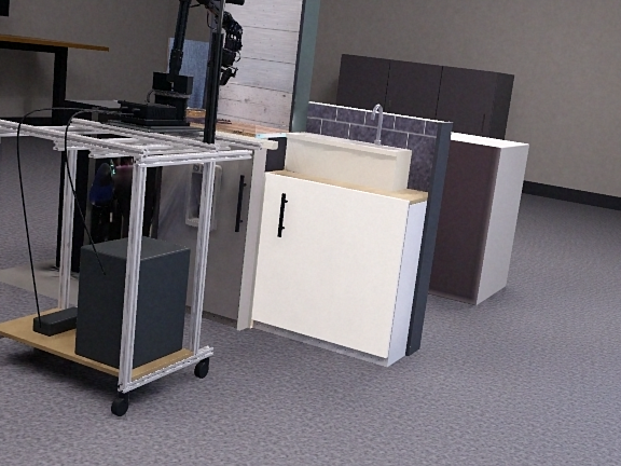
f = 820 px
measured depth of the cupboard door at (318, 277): 2.39 m
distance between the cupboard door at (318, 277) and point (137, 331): 0.66 m
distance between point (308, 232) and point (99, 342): 0.73 m
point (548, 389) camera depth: 2.29 m
